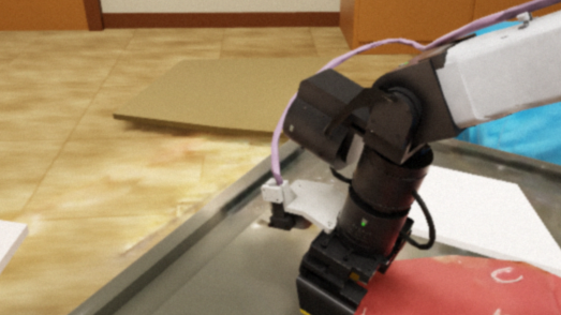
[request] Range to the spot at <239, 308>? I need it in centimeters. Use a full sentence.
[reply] From the viewpoint of this photo, the spot at <239, 308> is 56.4 cm away.
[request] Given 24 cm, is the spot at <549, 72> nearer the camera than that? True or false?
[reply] False.
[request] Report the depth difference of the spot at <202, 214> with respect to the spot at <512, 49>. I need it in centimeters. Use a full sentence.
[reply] From the camera, the spot at <202, 214> is more distant than the spot at <512, 49> by 35.7 cm.
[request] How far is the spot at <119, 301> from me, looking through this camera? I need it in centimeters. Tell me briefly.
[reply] The depth of the spot at <119, 301> is 57.9 cm.
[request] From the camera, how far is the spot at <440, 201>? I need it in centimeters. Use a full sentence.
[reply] The range from the camera to the spot at <440, 201> is 70.0 cm.
